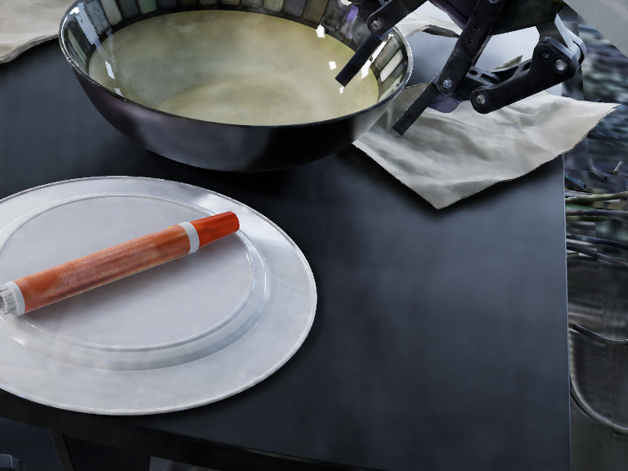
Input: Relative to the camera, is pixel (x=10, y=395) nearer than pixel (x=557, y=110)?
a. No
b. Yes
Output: b. Yes
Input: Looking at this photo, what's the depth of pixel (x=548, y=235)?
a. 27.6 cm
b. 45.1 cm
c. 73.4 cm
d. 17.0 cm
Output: c. 73.4 cm
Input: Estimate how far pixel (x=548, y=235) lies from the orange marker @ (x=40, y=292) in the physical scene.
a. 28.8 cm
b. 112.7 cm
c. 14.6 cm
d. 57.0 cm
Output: a. 28.8 cm
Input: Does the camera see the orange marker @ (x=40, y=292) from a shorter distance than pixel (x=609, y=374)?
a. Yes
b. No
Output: a. Yes
